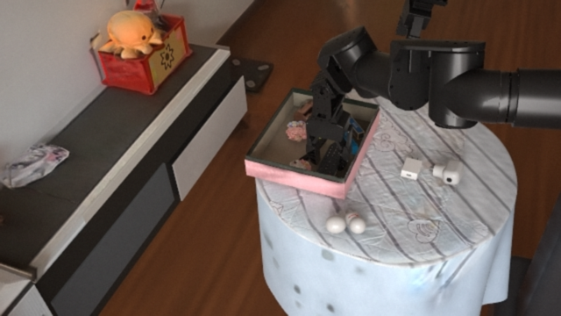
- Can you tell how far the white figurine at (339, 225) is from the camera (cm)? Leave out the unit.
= 114.4
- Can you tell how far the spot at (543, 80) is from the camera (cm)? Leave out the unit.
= 75.2
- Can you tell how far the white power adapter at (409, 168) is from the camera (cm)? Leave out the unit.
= 127.2
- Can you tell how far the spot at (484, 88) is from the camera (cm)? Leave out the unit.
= 77.5
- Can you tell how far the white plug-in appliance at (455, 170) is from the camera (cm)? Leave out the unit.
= 123.0
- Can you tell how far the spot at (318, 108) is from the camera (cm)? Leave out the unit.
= 113.6
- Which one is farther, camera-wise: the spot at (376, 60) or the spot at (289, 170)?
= spot at (289, 170)
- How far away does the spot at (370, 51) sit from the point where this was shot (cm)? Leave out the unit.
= 102.8
